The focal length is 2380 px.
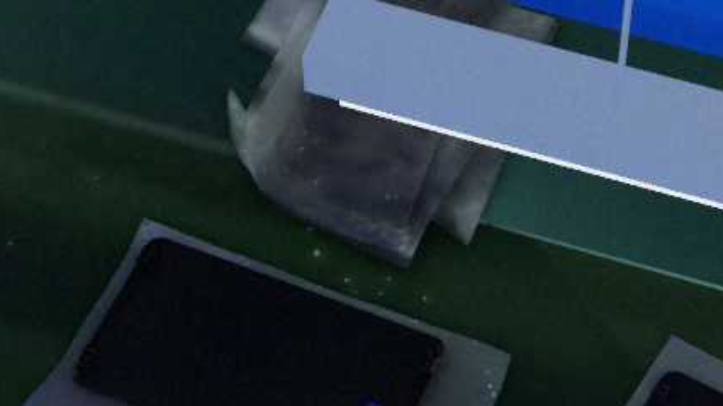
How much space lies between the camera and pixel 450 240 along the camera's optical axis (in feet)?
8.33

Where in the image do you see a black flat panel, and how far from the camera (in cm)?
(364,394), 242.2 cm

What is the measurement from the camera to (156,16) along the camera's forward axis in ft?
8.93

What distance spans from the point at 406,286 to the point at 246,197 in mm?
206

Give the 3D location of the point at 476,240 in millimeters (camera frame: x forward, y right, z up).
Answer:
(2539, 122, -40)

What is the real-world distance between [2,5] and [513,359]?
0.74 meters

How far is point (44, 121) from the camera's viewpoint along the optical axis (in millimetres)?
2642

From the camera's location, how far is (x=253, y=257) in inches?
99.78

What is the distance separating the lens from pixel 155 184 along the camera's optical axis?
2591 mm

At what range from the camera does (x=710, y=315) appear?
2.48 m

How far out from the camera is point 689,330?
97.23 inches

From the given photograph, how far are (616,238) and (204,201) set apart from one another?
0.45 metres

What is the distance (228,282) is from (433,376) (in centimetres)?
24.2

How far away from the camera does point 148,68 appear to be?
105.45 inches

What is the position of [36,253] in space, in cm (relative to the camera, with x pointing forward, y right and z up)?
(254.4, -34.6, -5.4)
